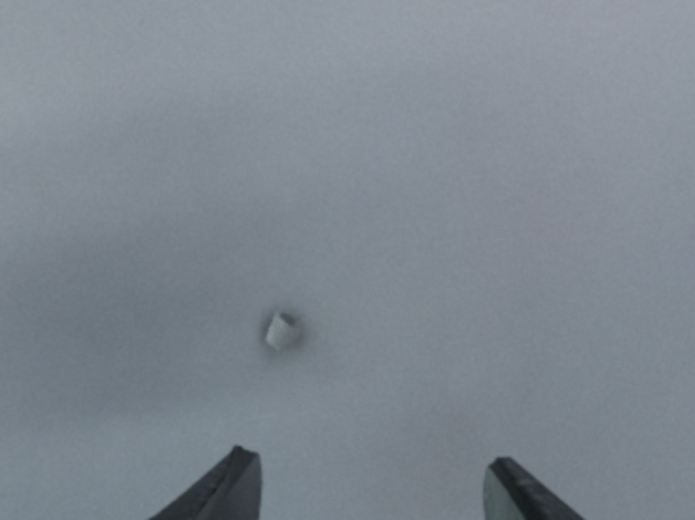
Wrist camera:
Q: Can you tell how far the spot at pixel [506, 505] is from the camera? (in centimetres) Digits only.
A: 12.1
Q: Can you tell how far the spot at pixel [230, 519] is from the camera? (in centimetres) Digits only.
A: 11.5
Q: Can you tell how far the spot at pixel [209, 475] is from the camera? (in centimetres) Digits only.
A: 12.5
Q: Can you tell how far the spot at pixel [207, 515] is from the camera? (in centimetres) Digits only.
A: 10.4
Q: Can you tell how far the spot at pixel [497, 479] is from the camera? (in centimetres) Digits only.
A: 13.0
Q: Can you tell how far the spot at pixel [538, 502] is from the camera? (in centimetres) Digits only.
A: 11.5
